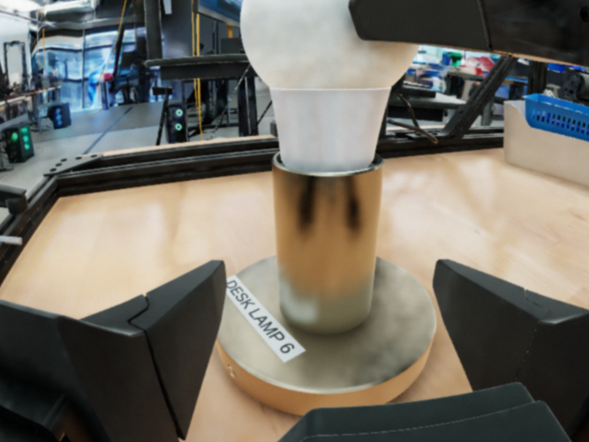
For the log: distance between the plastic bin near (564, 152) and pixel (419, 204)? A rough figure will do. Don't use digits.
Nine inches
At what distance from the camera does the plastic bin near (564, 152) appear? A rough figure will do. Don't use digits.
Thirteen inches
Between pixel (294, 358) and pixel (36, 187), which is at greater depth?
Pixel (36, 187)
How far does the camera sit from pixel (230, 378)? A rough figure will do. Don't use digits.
Five inches
